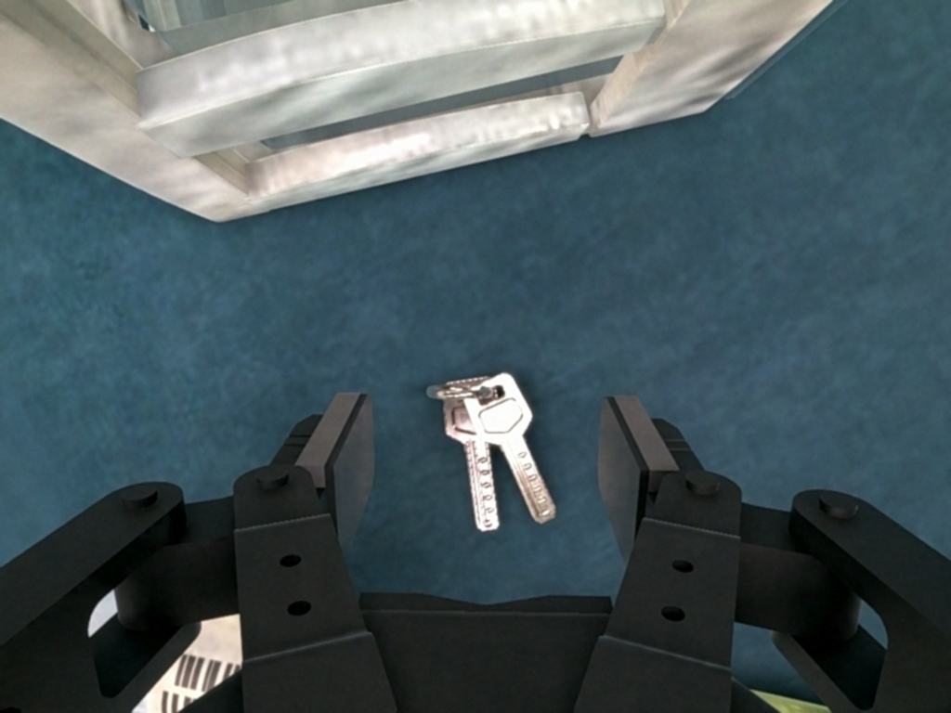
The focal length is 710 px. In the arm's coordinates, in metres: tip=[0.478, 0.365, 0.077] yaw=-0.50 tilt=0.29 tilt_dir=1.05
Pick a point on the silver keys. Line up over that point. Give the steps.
Silver keys: at (478, 412)
Spot straight below the gripper: (484, 417)
Error right in the image ≈ -0.002 m
Error up in the image ≈ 0.001 m
Image right, in the arm's axes = (cos(yaw), sin(yaw)) = (cos(-0.50), sin(-0.50)) = (0.878, -0.479)
Image up, in the arm's axes = (-sin(yaw), cos(yaw)) = (0.479, 0.878)
Move = error right × image right + error up × image up = -0.002 × (0.878, -0.479) + 0.001 × (0.479, 0.878) = (-0.001, 0.002) m
New position = tip + move = (0.478, 0.365) + (-0.001, 0.002) = (0.477, 0.367) m
Length of the move = √((-0.001)² + 0.002²) = 0.002 m
Lined up before moving (within 0.02 m)? 0.002 < 0.02, so yes
